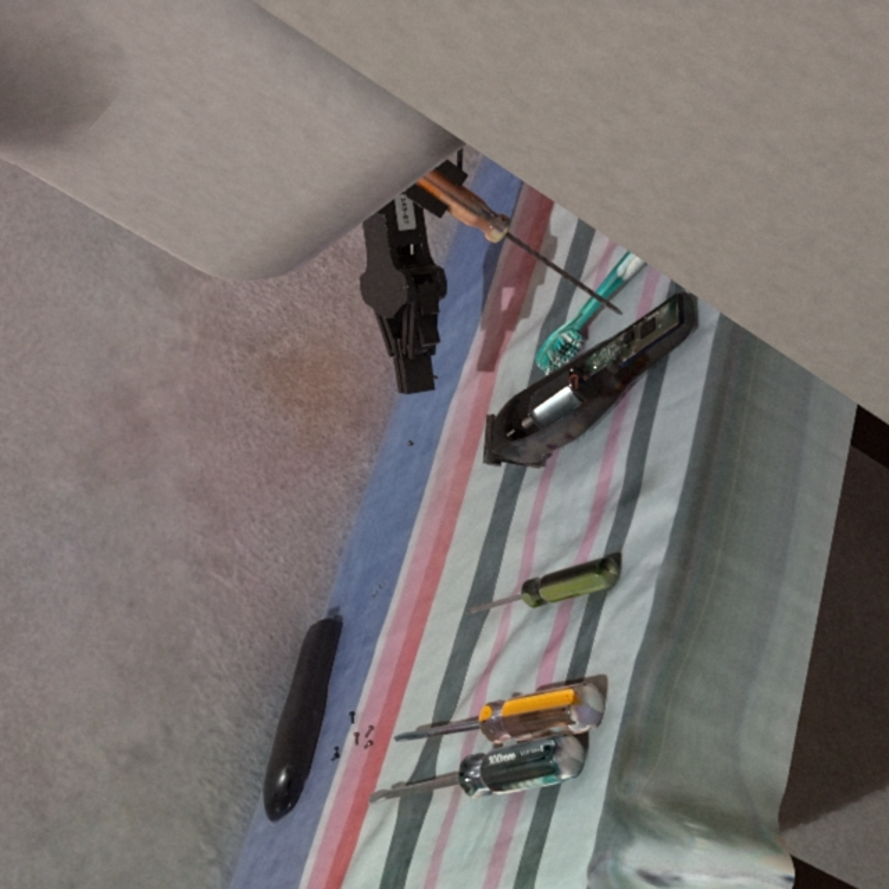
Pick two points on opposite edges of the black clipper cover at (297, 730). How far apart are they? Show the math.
Physical span ≈ 13.6 cm
Endpoints: (274, 826), (326, 618)
Span in pixels = √((326 − 274)² + (826 − 618)²) = 214 px
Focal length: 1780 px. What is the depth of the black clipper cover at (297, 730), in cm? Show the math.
Depth = focal length × physical span / span in pixels = 1780 × 13.6 / 214 = 113.1 cm
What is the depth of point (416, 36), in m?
0.519
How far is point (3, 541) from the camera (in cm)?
104.8
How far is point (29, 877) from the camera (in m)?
1.004
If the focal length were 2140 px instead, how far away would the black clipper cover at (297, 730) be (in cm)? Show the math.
Depth = focal length × physical span / span in pixels = 2140 × 13.6 / 214 = 136.0 cm
